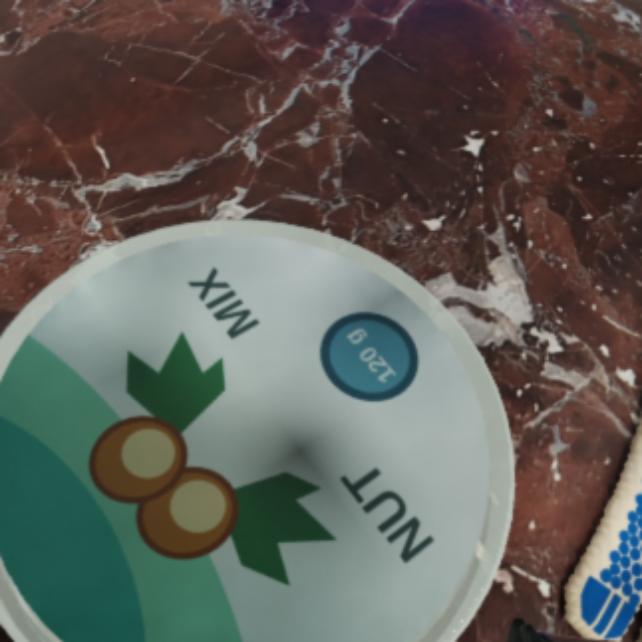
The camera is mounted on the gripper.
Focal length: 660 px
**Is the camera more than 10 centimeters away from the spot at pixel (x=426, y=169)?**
yes

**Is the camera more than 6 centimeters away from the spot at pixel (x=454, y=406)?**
yes

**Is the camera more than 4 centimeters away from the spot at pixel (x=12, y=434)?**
yes

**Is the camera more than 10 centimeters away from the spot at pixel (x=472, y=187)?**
yes

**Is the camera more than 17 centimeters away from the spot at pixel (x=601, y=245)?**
yes

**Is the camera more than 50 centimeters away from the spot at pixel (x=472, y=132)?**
no

